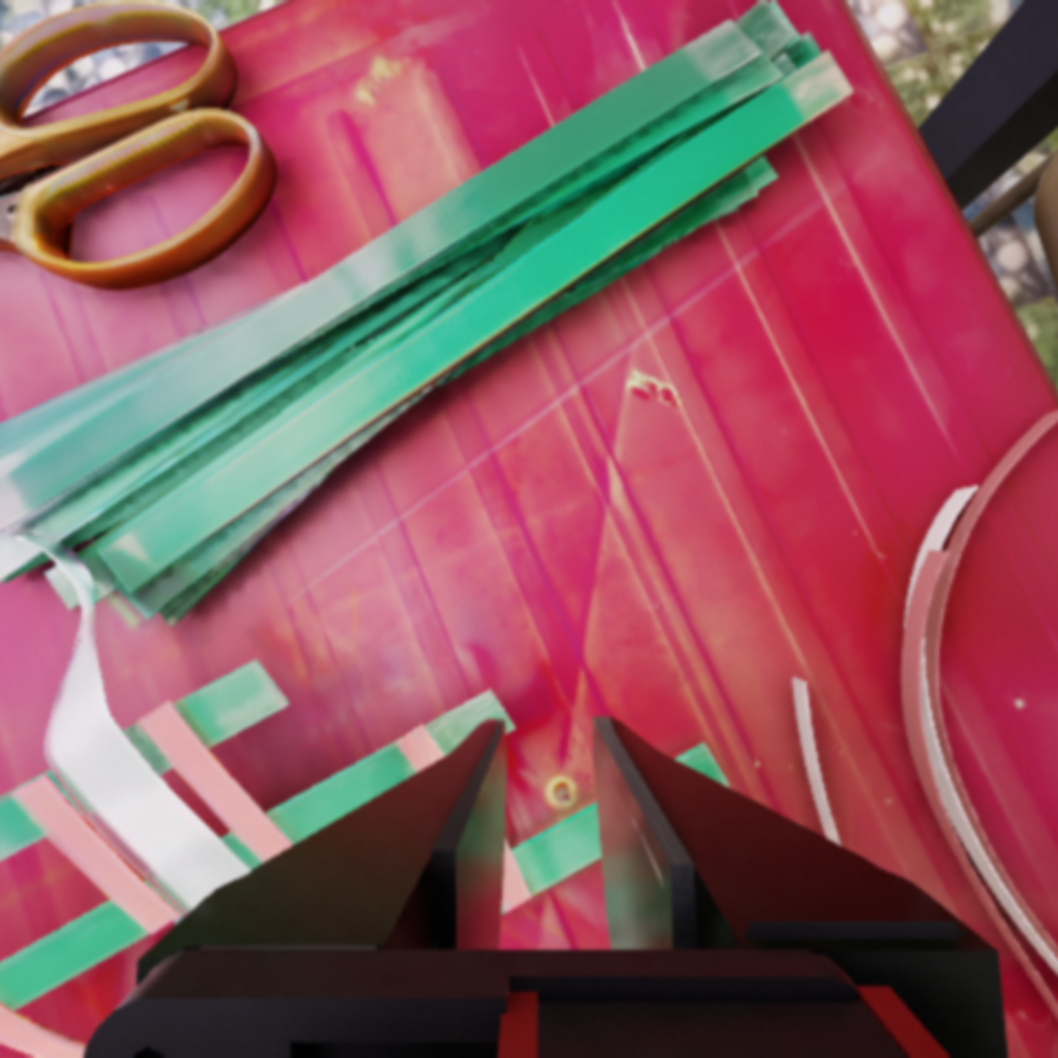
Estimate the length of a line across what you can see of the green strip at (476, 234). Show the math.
Real size ~ 18.6 cm
Edges: (302, 339), (768, 59)
Apparent size = sqrt((768 - 302)**2 + (339 - 59)**2) = 544 px
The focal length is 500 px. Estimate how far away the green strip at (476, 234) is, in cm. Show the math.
Depth = focal length * real size / apparent size = 500 * 18.6 / 544 = 17.1 cm
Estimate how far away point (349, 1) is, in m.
0.195
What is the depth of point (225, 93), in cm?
18.8
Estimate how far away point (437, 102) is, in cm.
19.1
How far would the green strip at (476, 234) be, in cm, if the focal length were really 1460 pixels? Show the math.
Depth = focal length * real size / apparent size = 1460 * 18.6 / 544 = 49.9 cm
